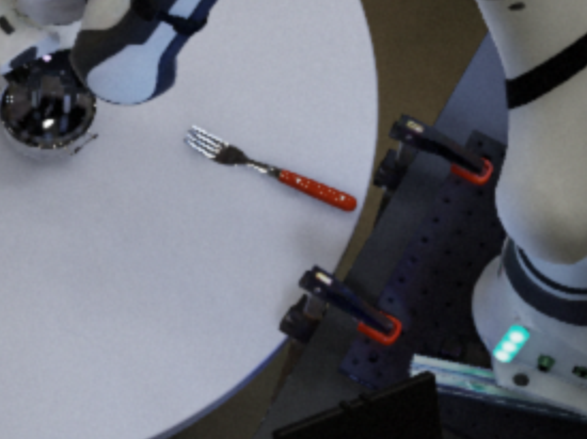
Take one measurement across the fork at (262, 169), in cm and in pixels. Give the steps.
Real size: about 19.4 cm
Edges: (186, 136), (354, 209)
Size in the image = sqrt((354 - 186)^2 + (209 - 136)^2) = 183 px
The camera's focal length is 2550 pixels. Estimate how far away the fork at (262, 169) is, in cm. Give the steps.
Distance = focal length * real size / size in the image = 2550 * 19.4 / 183 = 270.3 cm
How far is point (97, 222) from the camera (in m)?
2.665
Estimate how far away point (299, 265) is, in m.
2.650
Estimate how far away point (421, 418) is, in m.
1.987
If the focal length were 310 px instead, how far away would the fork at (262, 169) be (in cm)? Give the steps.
Distance = focal length * real size / size in the image = 310 * 19.4 / 183 = 32.9 cm
